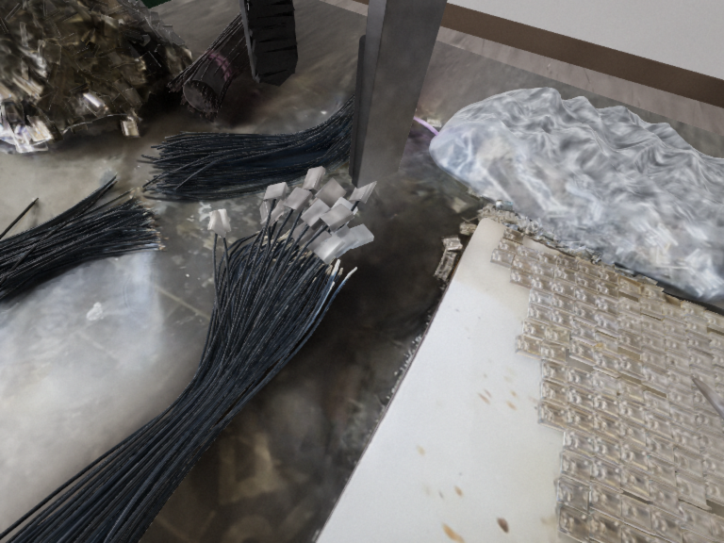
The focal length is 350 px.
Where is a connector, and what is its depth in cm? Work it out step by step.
Location: (556, 392)
Opposite edges: (541, 389), (567, 397)
Span in pixels = √((567 - 541)² + (397 - 389)²) = 27 px
Actual span ≈ 1.7 cm
Depth = focal length · actual span / span in pixels = 350 · 1.7 / 27 = 22.0 cm
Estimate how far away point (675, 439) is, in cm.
21.1
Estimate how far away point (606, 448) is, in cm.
20.4
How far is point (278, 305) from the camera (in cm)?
20.4
